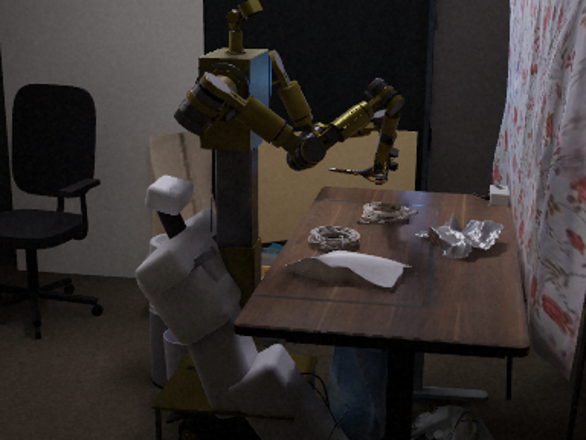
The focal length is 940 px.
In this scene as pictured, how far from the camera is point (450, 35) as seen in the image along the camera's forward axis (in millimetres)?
4678

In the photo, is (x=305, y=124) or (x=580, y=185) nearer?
(x=580, y=185)

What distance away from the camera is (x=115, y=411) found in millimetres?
3763

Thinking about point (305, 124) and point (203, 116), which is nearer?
point (203, 116)

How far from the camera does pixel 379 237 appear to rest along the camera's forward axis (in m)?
3.095

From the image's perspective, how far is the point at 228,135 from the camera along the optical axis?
2.991m

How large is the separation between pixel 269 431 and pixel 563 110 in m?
1.476

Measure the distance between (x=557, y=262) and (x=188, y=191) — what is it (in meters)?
1.283

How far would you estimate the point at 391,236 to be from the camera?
3.112 metres

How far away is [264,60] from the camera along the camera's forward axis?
3.133m

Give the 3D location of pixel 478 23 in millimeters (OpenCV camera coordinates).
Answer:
(924, -978, 4637)

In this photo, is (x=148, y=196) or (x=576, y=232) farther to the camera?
(x=148, y=196)

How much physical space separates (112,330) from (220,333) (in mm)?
1601

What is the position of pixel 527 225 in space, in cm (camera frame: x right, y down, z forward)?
(71.1, 1.6, 281.9)

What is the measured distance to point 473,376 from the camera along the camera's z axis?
4.077 metres

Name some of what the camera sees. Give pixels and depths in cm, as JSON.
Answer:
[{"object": "grey scissors", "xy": [363, 173], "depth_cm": 313.5}, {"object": "white coiled cable", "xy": [345, 242], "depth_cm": 294.5}, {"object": "white towel", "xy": [328, 266], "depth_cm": 265.3}, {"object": "crumpled silver foil", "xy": [476, 232], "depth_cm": 300.6}]

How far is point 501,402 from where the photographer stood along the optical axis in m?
3.842

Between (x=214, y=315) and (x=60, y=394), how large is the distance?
3.962 feet
